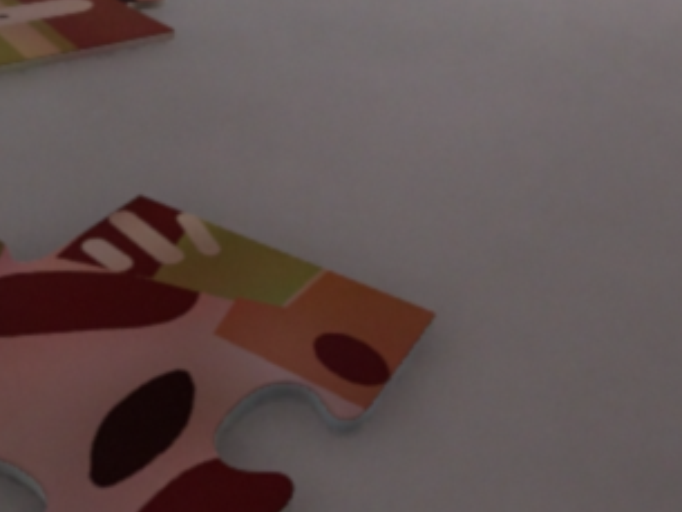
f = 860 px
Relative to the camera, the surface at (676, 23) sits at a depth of 19.8 cm.
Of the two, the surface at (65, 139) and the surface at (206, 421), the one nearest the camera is the surface at (206, 421).
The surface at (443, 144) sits 14.2 cm from the camera.
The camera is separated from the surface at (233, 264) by 10.7 cm.
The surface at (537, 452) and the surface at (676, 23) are 14.5 cm apart.
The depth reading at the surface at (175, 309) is 9.9 cm.
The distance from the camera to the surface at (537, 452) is 8.7 cm.
